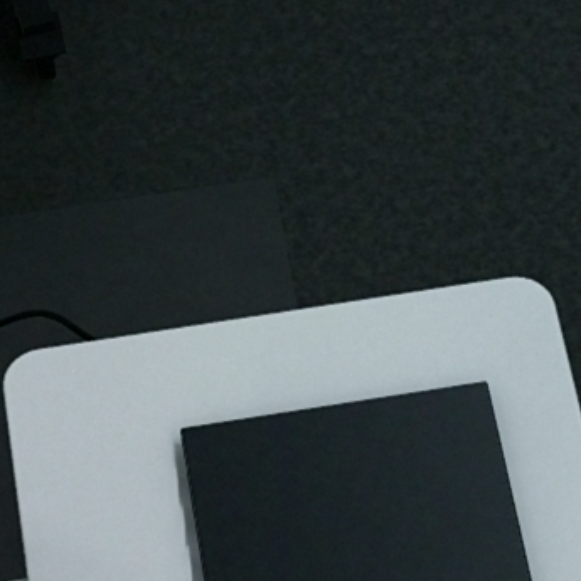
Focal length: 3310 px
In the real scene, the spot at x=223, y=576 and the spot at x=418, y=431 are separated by 0.6 feet, point to point.
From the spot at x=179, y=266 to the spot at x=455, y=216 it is 1.0 feet.
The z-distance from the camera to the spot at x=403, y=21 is 12.1 feet.
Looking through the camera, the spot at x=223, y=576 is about 7.7 feet away.
